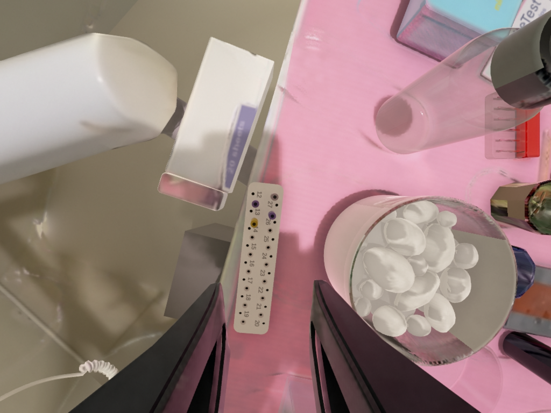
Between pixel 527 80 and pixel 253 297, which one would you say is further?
pixel 253 297

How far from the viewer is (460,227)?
15.7 centimetres

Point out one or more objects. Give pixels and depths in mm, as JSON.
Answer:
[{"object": "white block holder", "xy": [256, 263], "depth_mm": 158}, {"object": "cotton pellets", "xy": [398, 269], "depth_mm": 136}, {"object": "cotton pellet", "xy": [427, 208], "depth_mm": 144}, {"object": "white box", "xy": [224, 77], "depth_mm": 190}]

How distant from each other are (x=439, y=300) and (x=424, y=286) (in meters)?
0.01

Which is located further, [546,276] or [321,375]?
[546,276]

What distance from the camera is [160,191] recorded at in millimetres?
197

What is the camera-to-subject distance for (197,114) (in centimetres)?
19.0

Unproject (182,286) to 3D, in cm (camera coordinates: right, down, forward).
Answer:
(-26.3, 22.7, 84.4)

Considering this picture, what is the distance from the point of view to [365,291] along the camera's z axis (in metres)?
0.14

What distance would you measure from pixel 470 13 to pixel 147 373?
0.20 m

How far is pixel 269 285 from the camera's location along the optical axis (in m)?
0.16

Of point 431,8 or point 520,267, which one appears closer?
point 431,8

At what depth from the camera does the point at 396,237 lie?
143 mm

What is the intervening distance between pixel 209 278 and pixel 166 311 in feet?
0.50

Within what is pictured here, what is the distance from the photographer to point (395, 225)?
0.14m

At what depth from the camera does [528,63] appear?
8.3cm

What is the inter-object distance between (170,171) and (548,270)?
24.7cm

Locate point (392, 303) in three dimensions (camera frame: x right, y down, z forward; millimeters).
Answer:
(60, 49, 153)
